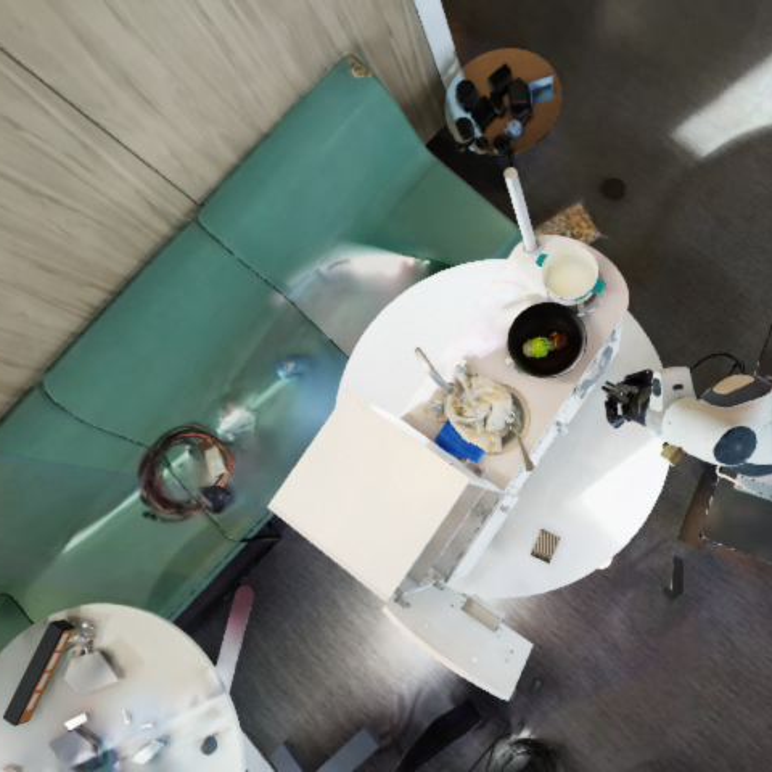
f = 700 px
Query: Work out how far the beige cloth at [475, 409] is from the black bowl at [555, 317].
Result: 0.27 metres
Query: For my lab report, what is the width of the black bowl?
Result: 0.17 metres
Query: Check whether the width of the cream pot is under 0.077 metres. Answer yes or no.
Result: no
Query: If you measured from the camera, would the cream pot or the white toy kitchen be closer?
Result: the white toy kitchen
Query: Distance of the black bowl from the lens?
Result: 1.56 metres
